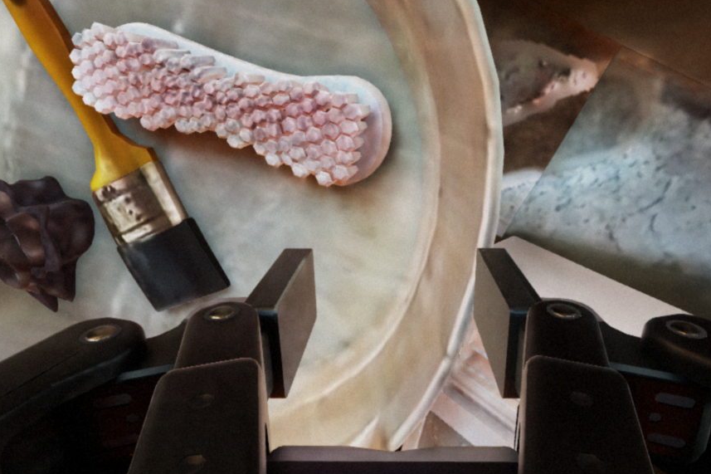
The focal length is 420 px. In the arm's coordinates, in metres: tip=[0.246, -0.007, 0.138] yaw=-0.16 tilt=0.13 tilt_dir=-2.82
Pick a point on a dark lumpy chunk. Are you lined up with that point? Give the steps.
Dark lumpy chunk: pixel (34, 256)
Spot straight below the gripper: (420, 176)
Error right in the picture ~ -0.229 m
Error up in the picture ~ -0.047 m
Picture right, in the arm's axes = (cos(yaw), sin(yaw)) = (cos(-0.16), sin(-0.16)) = (0.987, -0.159)
Picture up, in the arm's axes = (-sin(yaw), cos(yaw)) = (0.159, 0.987)
Move = error right * picture right + error up * picture up = -0.229 * (0.987, -0.159) + (-0.047) * (0.159, 0.987) = (-0.233, -0.010) m
Target = tip + move = (0.246, -0.007) + (-0.233, -0.010) = (0.013, -0.017) m
Length of the move = sqrt((-0.233)**2 + (-0.010)**2) = 0.233 m
Lined up (within 0.02 m)? 0.233 >= 0.02, so no
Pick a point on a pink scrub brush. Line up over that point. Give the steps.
Pink scrub brush: pixel (153, 65)
Spot straight below the gripper: (420, 176)
Error right in the picture ~ -0.134 m
Error up in the picture ~ 0.059 m
Picture right, in the arm's axes = (cos(yaw), sin(yaw)) = (cos(-0.16), sin(-0.16)) = (0.987, -0.159)
Picture up, in the arm's axes = (-sin(yaw), cos(yaw)) = (0.159, 0.987)
Move = error right * picture right + error up * picture up = -0.134 * (0.987, -0.159) + 0.059 * (0.159, 0.987) = (-0.123, 0.080) m
Target = tip + move = (0.246, -0.007) + (-0.123, 0.080) = (0.123, 0.073) m
Length of the move = sqrt((-0.123)**2 + 0.080**2) = 0.147 m
Lined up already (within 0.02 m)? 0.147 >= 0.02, so no
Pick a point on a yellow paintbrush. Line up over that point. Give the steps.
Yellow paintbrush: pixel (134, 168)
Spot straight below the gripper: (420, 176)
Error right in the picture ~ -0.173 m
Error up in the picture ~ 0.001 m
Picture right, in the arm's axes = (cos(yaw), sin(yaw)) = (cos(-0.16), sin(-0.16)) = (0.987, -0.159)
Picture up, in the arm's axes = (-sin(yaw), cos(yaw)) = (0.159, 0.987)
Move = error right * picture right + error up * picture up = -0.173 * (0.987, -0.159) + 0.001 * (0.159, 0.987) = (-0.171, 0.028) m
Target = tip + move = (0.246, -0.007) + (-0.171, 0.028) = (0.075, 0.021) m
Length of the move = sqrt((-0.171)**2 + 0.028**2) = 0.173 m
Lined up already (within 0.02 m)? 0.173 >= 0.02, so no
